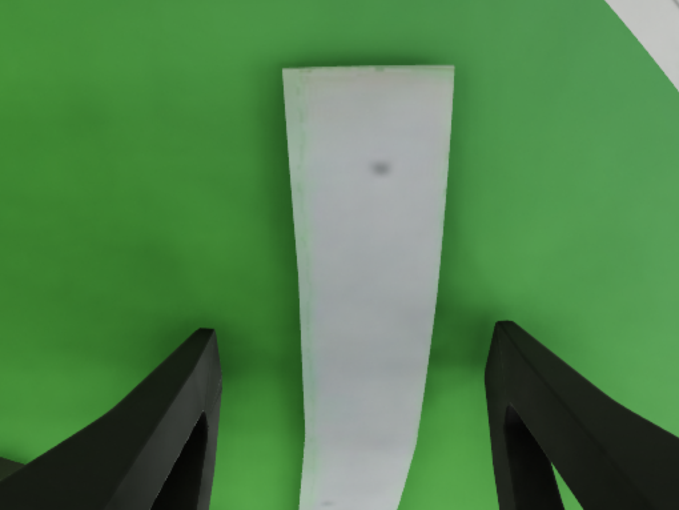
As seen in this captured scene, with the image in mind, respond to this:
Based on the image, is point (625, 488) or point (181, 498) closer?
point (625, 488)

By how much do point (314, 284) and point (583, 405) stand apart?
4.6 cm

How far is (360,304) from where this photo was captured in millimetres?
102

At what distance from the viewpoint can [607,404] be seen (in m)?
0.073

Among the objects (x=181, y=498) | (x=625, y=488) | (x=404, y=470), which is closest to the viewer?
(x=625, y=488)

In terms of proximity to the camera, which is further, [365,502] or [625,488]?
[365,502]

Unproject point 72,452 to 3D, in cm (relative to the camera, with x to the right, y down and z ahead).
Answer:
(-3.0, 2.3, 6.5)

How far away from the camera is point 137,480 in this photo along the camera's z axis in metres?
0.067

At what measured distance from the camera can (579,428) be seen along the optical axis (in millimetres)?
69

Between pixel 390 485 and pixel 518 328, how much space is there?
5.2cm

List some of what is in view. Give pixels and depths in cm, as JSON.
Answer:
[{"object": "white strip", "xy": [388, 148], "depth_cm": 8.7}]

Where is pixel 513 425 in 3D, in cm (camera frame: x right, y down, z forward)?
(2.8, 2.8, 9.8)

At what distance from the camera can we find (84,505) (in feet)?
0.185

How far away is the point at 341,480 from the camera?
0.130 metres

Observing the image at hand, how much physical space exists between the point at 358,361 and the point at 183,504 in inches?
1.52

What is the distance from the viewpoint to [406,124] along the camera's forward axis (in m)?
0.085

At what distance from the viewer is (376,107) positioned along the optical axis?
0.083m

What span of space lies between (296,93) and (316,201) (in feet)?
0.055
